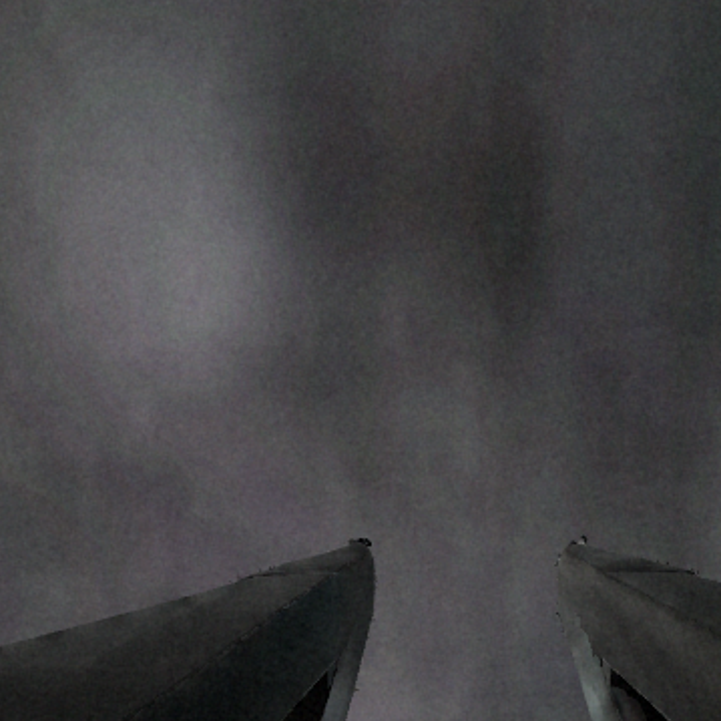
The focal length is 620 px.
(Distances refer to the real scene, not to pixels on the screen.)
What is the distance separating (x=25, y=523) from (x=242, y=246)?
0.13 m

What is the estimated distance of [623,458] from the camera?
204mm

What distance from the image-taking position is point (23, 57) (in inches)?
8.28

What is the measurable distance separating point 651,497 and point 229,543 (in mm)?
151

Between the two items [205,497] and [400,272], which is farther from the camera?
[205,497]

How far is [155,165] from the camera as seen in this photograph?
0.21 m

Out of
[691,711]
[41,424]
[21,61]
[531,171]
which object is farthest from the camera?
[41,424]

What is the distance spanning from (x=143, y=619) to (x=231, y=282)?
16.1 centimetres

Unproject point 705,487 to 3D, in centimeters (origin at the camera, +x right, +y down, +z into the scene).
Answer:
(12.1, 4.4, 20.1)

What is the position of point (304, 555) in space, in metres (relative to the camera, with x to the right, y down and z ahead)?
(-0.018, 0.069, 0.230)

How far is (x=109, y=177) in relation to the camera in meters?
0.21

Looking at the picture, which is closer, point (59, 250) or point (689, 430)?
point (689, 430)

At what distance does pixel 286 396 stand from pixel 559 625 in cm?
12.9

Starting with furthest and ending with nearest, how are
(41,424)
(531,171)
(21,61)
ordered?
(41,424) > (21,61) > (531,171)

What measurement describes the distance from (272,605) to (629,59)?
188 millimetres

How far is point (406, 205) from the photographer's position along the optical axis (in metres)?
0.20

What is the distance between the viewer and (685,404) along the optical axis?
7.73 inches

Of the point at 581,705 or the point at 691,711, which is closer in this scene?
the point at 691,711

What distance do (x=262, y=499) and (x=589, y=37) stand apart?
188mm

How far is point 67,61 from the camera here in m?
0.21

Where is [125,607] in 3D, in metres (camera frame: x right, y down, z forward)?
(-0.083, 0.090, 0.246)

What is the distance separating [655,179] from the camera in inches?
7.25

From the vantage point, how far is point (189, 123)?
0.675 ft
